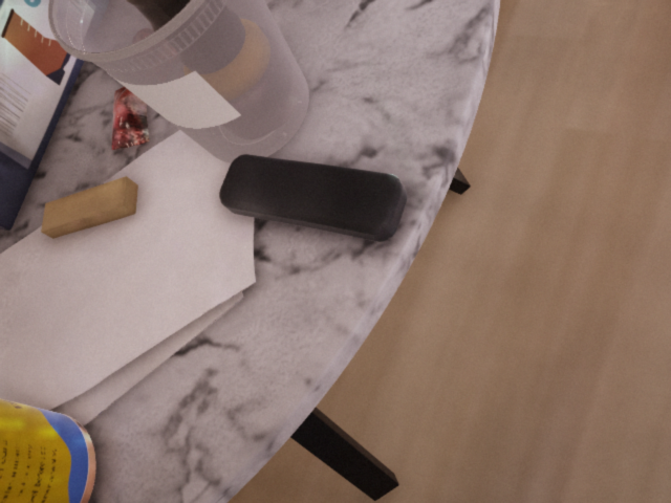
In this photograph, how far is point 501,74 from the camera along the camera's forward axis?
128.0cm

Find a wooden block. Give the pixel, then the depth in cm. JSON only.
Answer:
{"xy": [117, 195], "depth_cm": 46.0}

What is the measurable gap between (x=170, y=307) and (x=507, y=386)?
76.6 centimetres

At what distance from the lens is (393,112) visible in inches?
16.43

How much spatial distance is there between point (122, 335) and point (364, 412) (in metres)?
0.764

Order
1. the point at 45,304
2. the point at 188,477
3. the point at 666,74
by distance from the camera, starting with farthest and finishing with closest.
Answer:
1. the point at 666,74
2. the point at 45,304
3. the point at 188,477

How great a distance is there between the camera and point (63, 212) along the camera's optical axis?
1.563ft

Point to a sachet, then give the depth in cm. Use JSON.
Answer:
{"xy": [130, 129], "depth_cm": 50.1}

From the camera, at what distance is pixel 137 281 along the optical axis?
1.434 feet

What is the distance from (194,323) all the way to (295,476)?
0.802 metres

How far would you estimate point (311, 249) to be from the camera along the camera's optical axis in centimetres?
40.2

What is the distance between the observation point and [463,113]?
0.397 meters

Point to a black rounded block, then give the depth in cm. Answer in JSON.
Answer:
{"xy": [361, 211], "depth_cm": 37.6}

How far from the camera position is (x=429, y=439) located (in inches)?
42.12

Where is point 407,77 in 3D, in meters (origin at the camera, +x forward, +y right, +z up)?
(0.424, 0.047, 0.114)

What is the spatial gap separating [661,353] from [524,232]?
0.294 metres

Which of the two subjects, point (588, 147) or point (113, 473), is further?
point (588, 147)

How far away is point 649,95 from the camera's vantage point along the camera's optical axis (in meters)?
1.145

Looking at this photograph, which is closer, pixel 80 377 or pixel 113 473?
pixel 113 473

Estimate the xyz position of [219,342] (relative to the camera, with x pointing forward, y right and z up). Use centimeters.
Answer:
(40.3, -7.2, -5.7)
